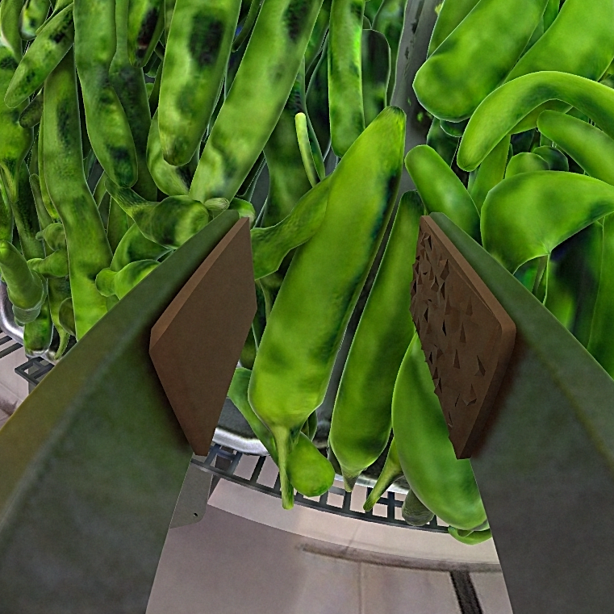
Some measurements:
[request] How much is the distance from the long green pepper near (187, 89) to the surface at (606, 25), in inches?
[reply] 9.1
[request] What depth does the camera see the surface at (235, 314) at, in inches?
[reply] 2.8
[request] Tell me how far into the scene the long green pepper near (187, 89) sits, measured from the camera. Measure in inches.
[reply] 5.5
